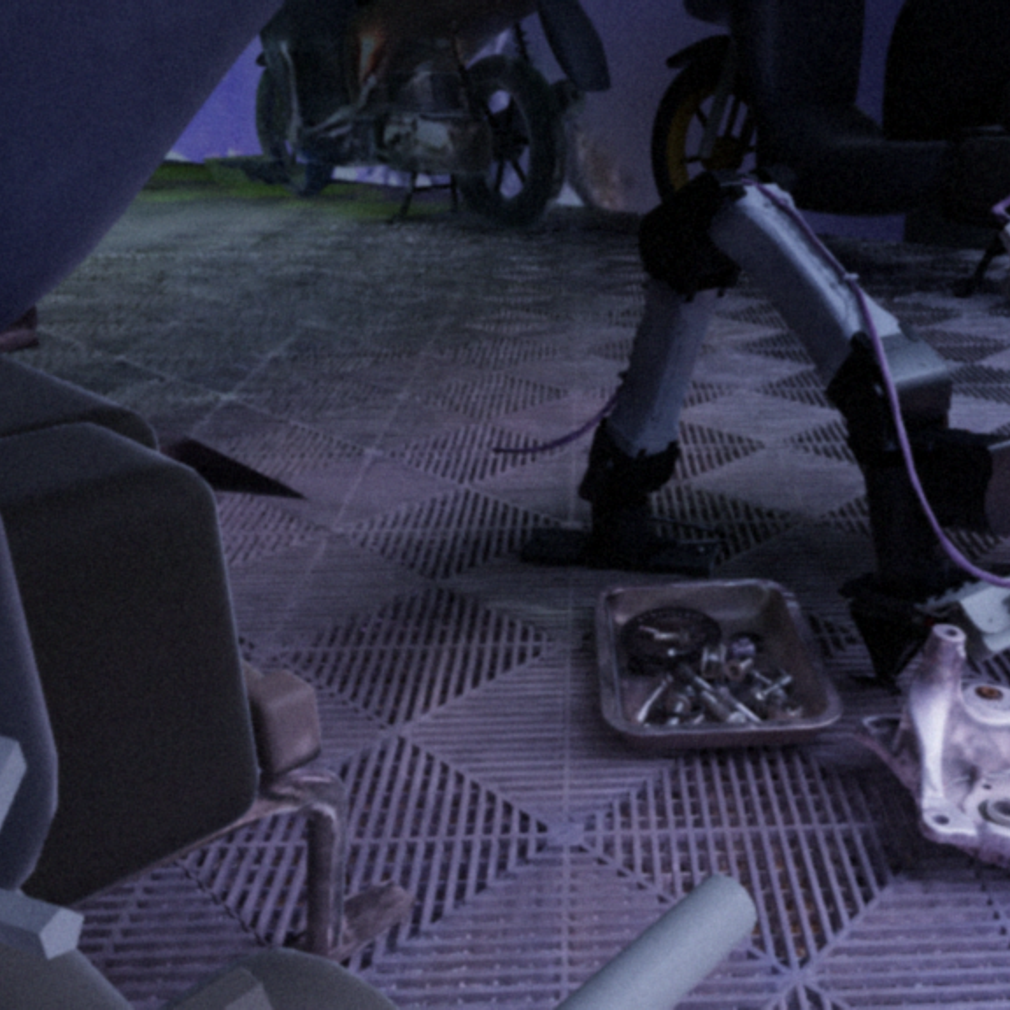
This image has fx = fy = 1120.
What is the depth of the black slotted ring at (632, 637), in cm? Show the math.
Actual span: about 9.6 cm
Edges: (618, 635), (722, 635)
Span in pixels = 722 - 618 = 104 px
Depth = focal length * actual span / span in pixels = 1120 * 9.6 / 104 = 103.4 cm
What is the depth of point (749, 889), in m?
0.765
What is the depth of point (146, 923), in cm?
71.4
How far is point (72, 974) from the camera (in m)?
0.237
